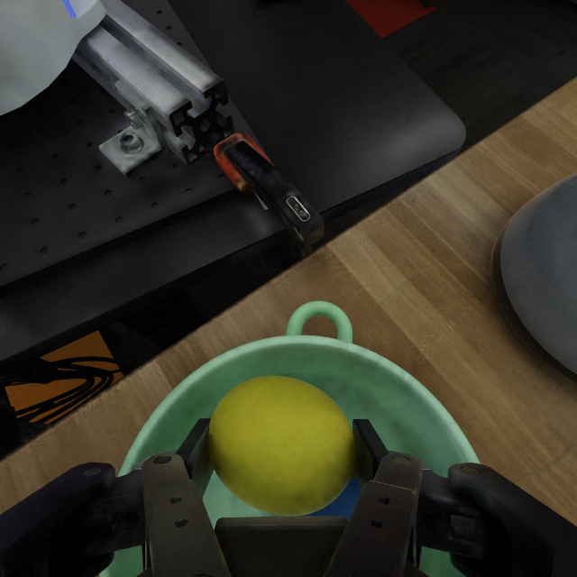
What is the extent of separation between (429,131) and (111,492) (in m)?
0.305

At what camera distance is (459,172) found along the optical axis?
0.867ft

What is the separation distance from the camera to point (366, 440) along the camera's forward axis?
5.06 inches

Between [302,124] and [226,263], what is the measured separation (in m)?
0.133

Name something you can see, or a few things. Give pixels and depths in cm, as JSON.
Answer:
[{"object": "yellow toy lemon", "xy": [304, 430], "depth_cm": 12.5}]

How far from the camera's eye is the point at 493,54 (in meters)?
1.415

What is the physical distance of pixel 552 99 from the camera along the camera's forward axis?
29.1 cm

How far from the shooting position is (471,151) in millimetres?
272

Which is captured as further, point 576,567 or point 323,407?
point 323,407

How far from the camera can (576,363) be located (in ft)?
0.600

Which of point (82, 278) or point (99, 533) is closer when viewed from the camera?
point (99, 533)

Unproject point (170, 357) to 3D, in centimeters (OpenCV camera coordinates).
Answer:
(-7.3, 4.3, 21.6)

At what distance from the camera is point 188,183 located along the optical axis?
0.815 ft

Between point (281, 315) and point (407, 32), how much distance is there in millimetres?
1743

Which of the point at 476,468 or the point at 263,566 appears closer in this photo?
the point at 263,566

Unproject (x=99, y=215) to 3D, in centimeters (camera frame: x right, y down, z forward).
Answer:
(-12.9, -5.0, 23.8)

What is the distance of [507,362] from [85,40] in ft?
1.144

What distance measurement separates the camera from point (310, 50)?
0.316 metres
